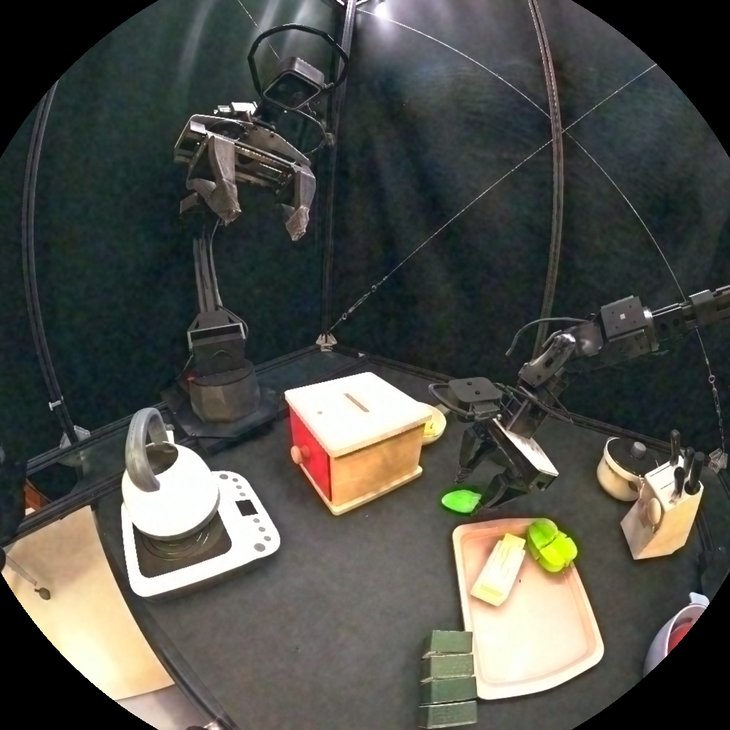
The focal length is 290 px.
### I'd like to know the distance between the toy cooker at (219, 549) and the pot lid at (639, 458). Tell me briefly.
It comes to 59.6 cm.

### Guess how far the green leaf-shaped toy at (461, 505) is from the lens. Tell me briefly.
The depth is 34.3 cm.

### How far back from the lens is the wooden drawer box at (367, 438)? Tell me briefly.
Estimated at 30.9 cm.

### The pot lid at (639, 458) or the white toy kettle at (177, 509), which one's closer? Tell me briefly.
The white toy kettle, I think.

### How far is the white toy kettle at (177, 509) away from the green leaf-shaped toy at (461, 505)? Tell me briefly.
About 34.3 cm.

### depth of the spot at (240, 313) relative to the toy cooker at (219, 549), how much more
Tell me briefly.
41.4 cm behind.

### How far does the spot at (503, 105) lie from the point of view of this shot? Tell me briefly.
Somewhere near 40.5 cm.

